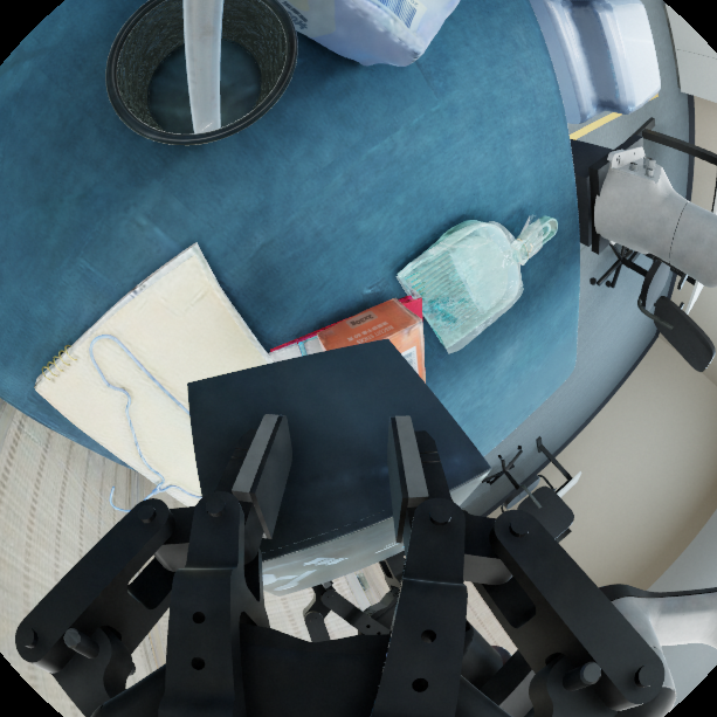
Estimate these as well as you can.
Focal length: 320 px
1. Is distance camera to the blue clothes hanger @ 126,409 smaller than 20 cm? True or false?
false
2. Please tell me the depth of the surface at 336,406 as seen from the camera. Answer in a sentence.
Its depth is about 13.5 cm.
3. Depth of the surface at 387,274 from the viewer? Answer in a sentence.
It's 31.8 cm away.
